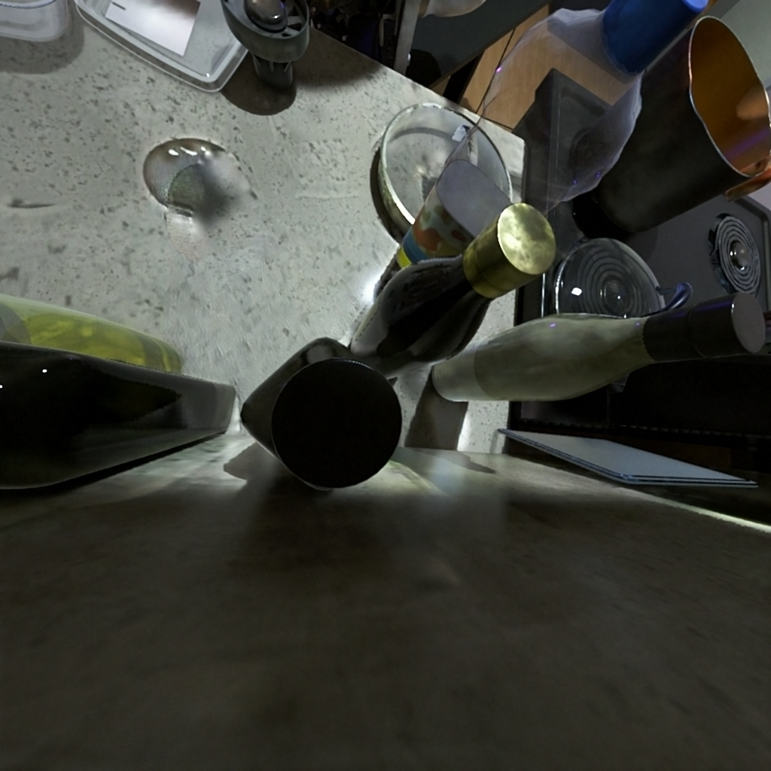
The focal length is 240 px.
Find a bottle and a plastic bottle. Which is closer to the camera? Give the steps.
Bottle: at (494, 366), depth: about 24.4 cm
Plastic bottle: at (561, 66), depth: about 14.4 cm
Comparison: 14.4 < 24.4
Answer: plastic bottle
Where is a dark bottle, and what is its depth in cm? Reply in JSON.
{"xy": [138, 406], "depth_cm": 13.1}
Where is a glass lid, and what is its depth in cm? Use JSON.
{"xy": [609, 277], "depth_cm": 37.0}
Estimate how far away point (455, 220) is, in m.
0.252
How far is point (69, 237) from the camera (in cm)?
26.0
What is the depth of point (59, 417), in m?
0.094
